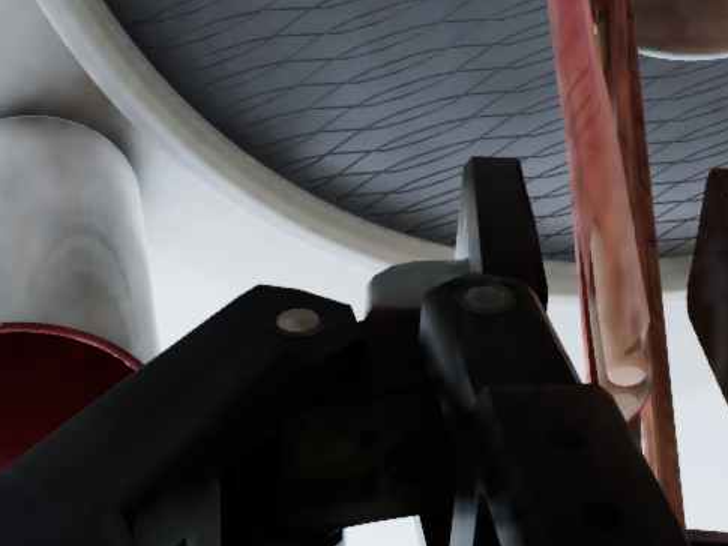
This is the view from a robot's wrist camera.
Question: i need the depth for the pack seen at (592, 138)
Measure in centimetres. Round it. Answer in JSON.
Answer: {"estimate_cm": 18}

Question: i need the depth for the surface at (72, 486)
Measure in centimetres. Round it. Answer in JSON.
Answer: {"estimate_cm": 10}

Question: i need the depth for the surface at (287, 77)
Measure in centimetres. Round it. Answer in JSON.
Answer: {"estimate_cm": 41}

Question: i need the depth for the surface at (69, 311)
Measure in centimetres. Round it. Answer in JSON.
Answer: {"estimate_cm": 36}

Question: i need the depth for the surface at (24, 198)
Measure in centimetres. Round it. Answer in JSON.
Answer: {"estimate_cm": 39}

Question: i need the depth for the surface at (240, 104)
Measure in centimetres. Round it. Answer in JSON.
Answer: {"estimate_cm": 41}

